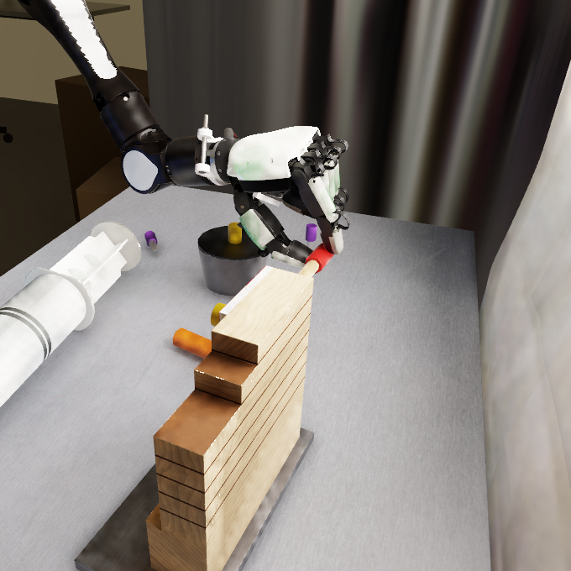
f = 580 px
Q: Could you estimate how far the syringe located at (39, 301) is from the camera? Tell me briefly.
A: It's roughly 58.3 centimeters from the lens.
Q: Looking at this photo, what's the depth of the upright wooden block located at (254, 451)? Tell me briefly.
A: About 40.6 centimeters from the camera.
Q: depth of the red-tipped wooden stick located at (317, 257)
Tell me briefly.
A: It's 60.8 centimeters away.
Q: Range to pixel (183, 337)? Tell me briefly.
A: Depth: 62.5 centimeters.
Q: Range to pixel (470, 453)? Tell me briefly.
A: I'd say 52.7 centimeters.
